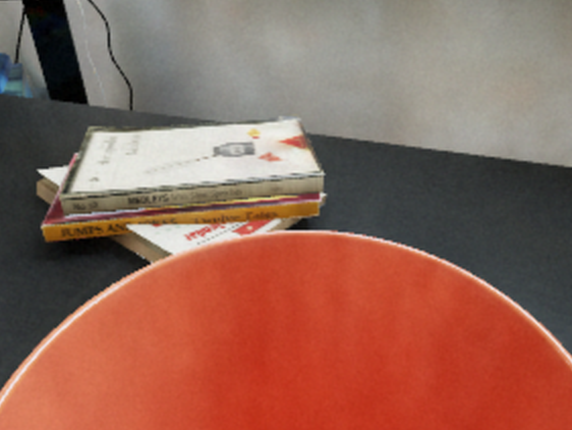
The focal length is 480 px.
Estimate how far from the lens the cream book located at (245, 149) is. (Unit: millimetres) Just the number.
374

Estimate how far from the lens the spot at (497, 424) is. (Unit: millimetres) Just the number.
78

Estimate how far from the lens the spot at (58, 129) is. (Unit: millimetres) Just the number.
521

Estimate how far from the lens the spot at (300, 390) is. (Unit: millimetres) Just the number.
107

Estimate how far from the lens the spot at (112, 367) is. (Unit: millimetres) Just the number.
81

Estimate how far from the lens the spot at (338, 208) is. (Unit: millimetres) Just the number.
373

